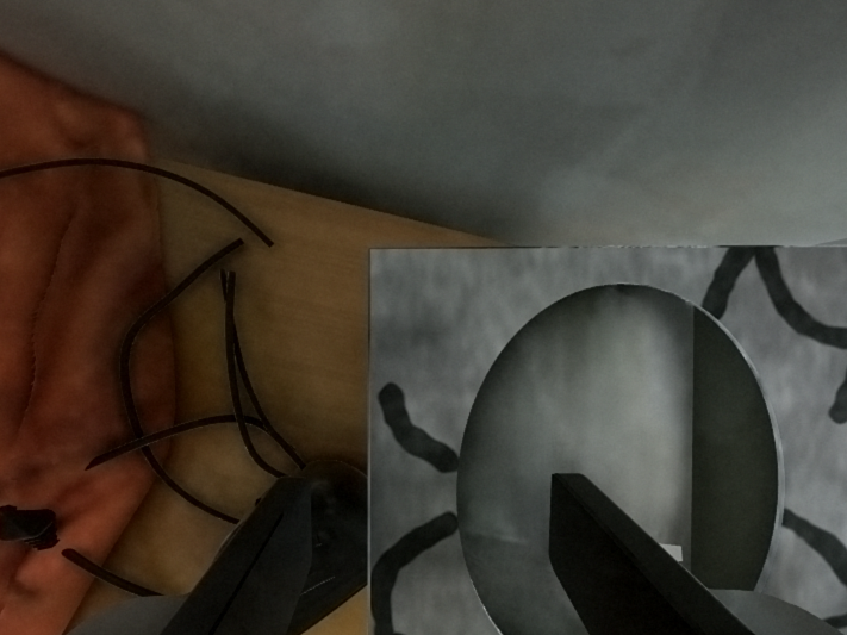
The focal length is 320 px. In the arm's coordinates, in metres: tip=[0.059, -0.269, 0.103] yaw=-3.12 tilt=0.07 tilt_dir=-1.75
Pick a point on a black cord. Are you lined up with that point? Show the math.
Black cord: at (234, 341)
Spot straight below the gripper: (422, 464)
Error right in the image ≈ -0.097 m
Error up in the image ≈ 0.035 m
Image right, in the arm's axes = (cos(yaw), sin(yaw)) = (cos(-3.12), sin(-3.12)) = (-1.000, -0.022)
Image up, in the arm's axes = (-sin(yaw), cos(yaw)) = (0.022, -1.000)
Move = error right × image right + error up × image up = -0.097 × (-1.000, -0.022) + 0.035 × (0.022, -1.000) = (0.098, -0.033) m
Target = tip + move = (0.059, -0.269) + (0.098, -0.033) = (0.157, -0.302) m
Length of the move = √(0.098² + (-0.033)²) = 0.103 m
Lined up (within 0.02 m)? 0.103 ≥ 0.02, so no
